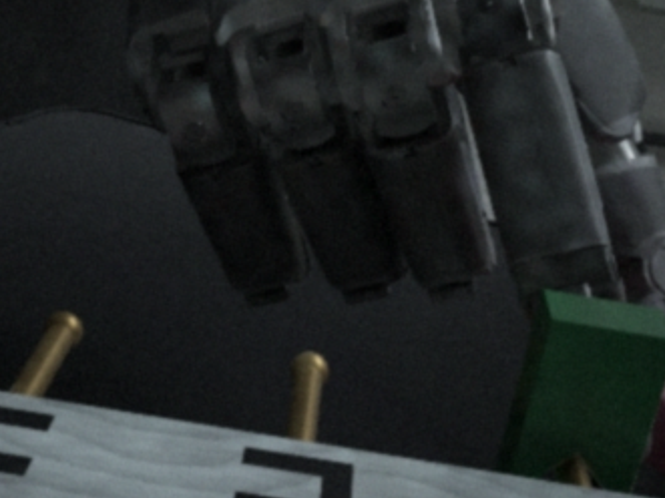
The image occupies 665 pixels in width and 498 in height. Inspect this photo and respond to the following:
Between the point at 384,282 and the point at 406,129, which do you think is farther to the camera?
the point at 384,282

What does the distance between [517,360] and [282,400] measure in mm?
89

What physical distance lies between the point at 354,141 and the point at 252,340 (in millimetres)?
146

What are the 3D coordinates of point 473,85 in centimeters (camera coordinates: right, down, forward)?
(2.5, -2.9, 19.6)

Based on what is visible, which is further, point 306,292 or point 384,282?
point 306,292

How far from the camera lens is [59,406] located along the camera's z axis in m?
0.150

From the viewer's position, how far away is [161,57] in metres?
0.224

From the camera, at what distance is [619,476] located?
164 millimetres

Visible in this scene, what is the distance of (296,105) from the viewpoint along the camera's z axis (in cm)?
21.0

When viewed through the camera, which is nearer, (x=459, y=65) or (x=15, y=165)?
(x=459, y=65)

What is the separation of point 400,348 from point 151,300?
83 millimetres

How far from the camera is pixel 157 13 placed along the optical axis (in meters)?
0.220

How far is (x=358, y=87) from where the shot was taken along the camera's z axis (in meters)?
0.205

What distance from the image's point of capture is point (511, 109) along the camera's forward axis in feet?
0.631

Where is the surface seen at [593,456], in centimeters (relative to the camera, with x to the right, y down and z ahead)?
(3.8, 3.0, 16.3)

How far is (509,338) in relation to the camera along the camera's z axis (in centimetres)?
38.3

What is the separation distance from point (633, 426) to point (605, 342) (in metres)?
0.014

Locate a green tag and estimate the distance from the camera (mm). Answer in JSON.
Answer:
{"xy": [597, 364], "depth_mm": 157}
